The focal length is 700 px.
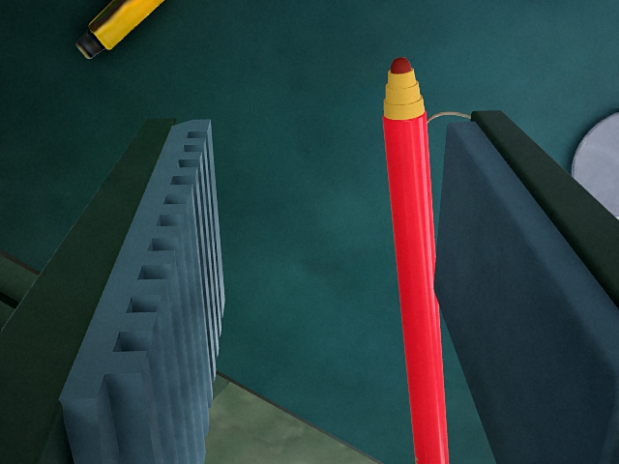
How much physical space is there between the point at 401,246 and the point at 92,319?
10.3cm

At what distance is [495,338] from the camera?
0.062m

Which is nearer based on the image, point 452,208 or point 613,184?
point 452,208

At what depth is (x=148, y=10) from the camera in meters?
0.226

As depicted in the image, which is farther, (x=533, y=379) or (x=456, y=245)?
(x=456, y=245)

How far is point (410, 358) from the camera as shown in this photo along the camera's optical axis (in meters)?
0.155

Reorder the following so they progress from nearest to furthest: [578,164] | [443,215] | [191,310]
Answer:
[191,310] < [443,215] < [578,164]

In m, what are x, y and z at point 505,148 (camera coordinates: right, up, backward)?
(0.019, 0.008, -0.069)

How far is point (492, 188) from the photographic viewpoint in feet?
0.204

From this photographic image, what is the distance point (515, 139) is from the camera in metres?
0.071

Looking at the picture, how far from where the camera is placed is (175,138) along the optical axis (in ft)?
0.237

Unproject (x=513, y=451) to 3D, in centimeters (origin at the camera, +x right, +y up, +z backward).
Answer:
(1.7, -1.8, -5.8)

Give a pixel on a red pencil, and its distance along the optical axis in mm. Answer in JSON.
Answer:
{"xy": [411, 133], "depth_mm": 129}

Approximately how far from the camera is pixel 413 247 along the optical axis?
5.51 inches

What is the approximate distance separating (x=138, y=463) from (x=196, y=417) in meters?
0.019

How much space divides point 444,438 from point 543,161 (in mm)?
116

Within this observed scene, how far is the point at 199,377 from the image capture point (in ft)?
0.211
